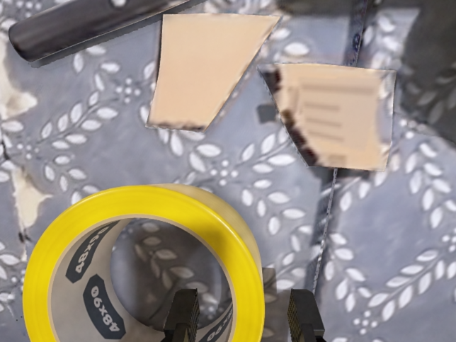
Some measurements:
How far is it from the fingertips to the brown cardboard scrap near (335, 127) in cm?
10.4 cm
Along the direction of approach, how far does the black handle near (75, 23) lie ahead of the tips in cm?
9.0 cm
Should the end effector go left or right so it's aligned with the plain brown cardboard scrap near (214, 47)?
left
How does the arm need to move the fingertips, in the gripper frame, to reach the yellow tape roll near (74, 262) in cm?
left by 8.0 cm; up by 0.6 cm; forward by 1.7 cm
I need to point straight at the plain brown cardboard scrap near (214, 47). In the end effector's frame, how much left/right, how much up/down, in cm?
left by 1.7 cm; up by 9.5 cm
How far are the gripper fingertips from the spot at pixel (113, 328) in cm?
8.5 cm
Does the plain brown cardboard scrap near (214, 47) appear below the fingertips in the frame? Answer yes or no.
no
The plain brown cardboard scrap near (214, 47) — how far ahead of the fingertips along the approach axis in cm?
9.1 cm
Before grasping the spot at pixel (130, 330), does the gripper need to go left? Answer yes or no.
yes
